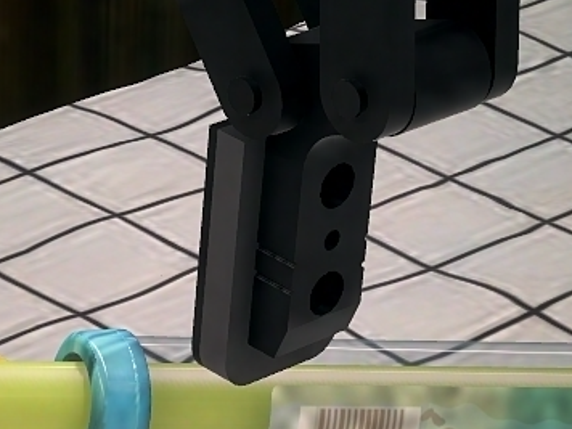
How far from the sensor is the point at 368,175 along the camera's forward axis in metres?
0.465

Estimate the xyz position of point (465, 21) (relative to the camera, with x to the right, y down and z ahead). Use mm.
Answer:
(23, -25, 447)

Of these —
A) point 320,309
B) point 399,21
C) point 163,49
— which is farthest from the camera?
point 163,49

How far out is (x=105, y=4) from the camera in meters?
1.423

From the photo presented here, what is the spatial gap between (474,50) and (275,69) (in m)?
0.025

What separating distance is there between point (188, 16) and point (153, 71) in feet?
3.212

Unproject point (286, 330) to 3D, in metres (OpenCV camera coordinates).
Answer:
(0.000, 0.015, 0.465)

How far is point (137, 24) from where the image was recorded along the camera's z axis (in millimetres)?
1426

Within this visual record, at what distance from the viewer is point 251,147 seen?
0.457 metres

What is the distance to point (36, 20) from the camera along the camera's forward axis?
1.430 meters

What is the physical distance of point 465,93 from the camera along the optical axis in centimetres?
44.3

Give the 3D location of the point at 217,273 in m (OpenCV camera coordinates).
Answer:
(-0.009, 0.008, 0.466)

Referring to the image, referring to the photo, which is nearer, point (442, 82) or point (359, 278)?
point (442, 82)

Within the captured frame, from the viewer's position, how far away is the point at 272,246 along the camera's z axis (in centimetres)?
46.3

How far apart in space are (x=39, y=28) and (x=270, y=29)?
3.247ft

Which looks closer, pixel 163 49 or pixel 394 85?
pixel 394 85

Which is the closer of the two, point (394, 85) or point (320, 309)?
point (394, 85)

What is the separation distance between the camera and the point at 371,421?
0.758 m

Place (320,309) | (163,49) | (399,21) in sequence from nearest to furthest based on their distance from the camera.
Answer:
1. (399,21)
2. (320,309)
3. (163,49)

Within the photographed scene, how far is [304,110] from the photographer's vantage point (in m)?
0.451

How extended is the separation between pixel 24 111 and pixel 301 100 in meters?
1.005

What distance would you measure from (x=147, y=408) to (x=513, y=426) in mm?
89
